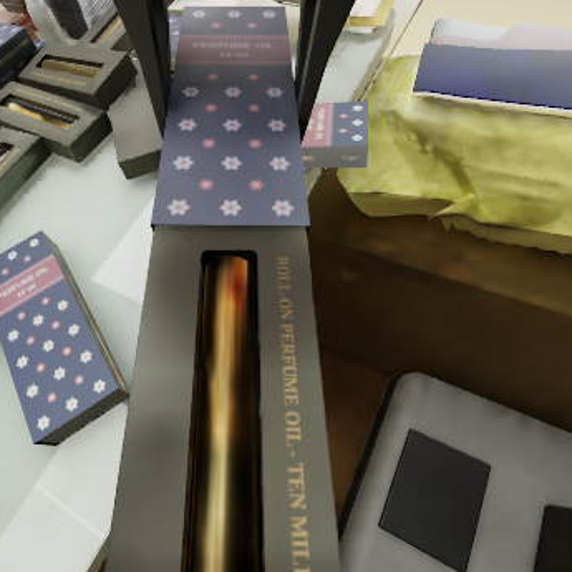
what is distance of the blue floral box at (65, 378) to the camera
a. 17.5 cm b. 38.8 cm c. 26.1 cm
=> a.
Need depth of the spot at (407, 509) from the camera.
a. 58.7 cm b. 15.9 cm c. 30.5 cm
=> a.
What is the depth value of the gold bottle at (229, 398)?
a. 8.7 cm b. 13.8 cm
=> a.
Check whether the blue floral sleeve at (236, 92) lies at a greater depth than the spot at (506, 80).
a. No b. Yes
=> a.
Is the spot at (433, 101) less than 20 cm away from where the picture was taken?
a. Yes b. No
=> b.
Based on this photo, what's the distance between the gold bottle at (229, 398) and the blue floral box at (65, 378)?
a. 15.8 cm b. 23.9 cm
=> a.
